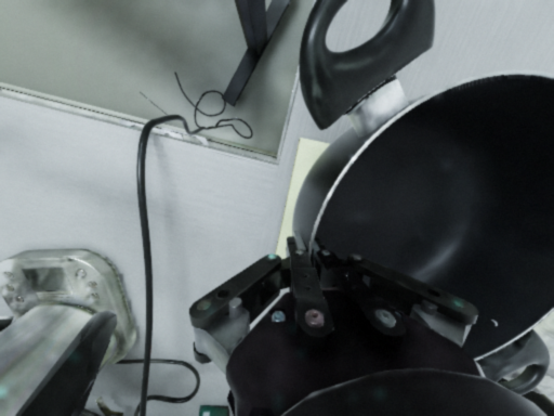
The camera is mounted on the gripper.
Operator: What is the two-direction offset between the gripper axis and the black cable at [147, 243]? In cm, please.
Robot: 18.4 cm to the left and 3.7 cm down
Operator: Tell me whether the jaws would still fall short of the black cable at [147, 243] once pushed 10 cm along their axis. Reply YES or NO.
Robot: NO
